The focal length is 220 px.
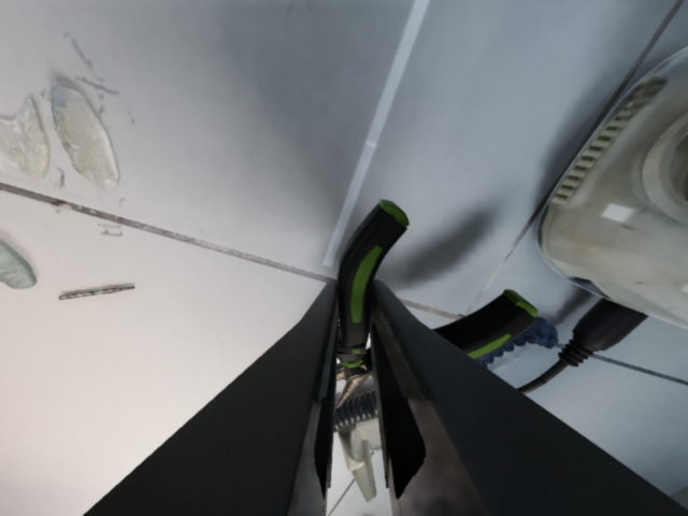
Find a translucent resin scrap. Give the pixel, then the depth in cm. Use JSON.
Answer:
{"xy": [73, 113], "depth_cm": 8.4}

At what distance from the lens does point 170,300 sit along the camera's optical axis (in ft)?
0.41

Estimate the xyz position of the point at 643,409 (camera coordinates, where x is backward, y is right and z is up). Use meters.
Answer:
(-0.182, 0.251, -0.126)

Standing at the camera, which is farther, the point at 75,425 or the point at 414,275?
the point at 75,425

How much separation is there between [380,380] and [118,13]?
157 mm

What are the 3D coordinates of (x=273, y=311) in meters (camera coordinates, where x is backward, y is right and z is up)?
(-0.129, -0.042, -0.032)

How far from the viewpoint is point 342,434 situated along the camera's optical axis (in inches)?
6.37

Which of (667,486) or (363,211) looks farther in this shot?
(667,486)

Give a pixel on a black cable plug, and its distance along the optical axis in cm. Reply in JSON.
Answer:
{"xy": [590, 335], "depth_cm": 11.9}

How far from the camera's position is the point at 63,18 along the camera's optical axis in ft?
0.25

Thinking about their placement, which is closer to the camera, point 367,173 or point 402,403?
point 402,403

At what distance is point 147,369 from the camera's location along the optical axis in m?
0.14

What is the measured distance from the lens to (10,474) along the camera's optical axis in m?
0.18

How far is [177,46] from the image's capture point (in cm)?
8.1

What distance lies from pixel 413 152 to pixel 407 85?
0.03 metres

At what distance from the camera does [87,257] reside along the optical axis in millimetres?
112

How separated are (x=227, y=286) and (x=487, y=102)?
15.3cm

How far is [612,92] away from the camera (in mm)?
92

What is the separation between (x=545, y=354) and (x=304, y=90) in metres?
0.22
